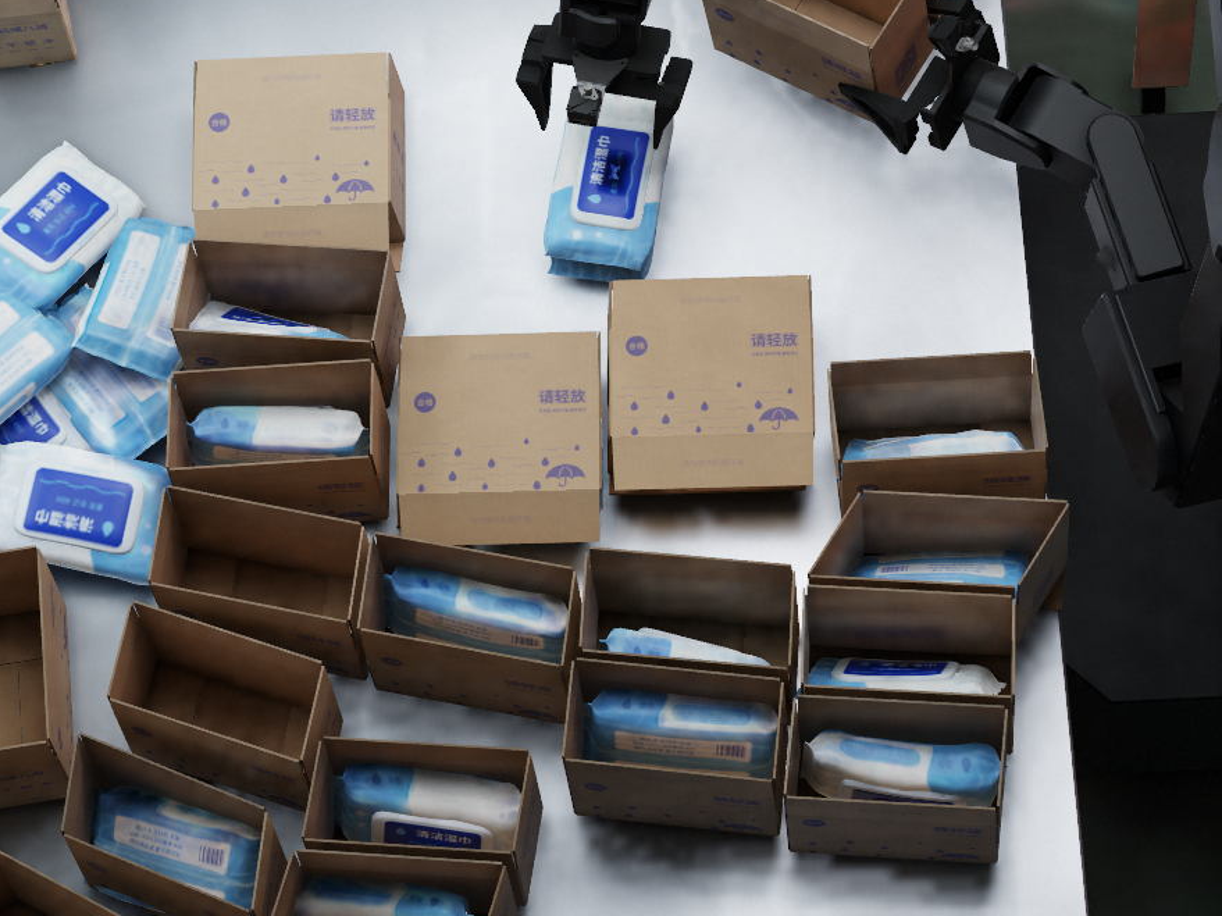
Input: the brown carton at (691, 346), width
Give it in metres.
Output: 0.18 meters
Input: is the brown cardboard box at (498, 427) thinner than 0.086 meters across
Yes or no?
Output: no
